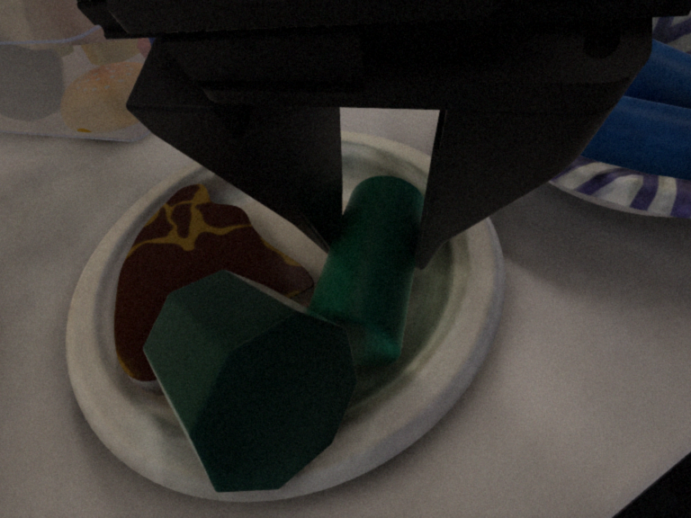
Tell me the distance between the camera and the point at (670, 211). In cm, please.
11.0cm.
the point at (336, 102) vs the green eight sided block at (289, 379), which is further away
The green eight sided block at (289, 379).
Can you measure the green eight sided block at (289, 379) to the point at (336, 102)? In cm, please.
5.3cm.
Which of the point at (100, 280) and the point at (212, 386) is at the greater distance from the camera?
The point at (100, 280).
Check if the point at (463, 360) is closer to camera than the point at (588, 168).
Yes.
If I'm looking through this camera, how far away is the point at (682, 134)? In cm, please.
12.6cm.
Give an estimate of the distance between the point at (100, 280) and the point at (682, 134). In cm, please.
20.5cm.
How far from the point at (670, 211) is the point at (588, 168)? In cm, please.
2.4cm.
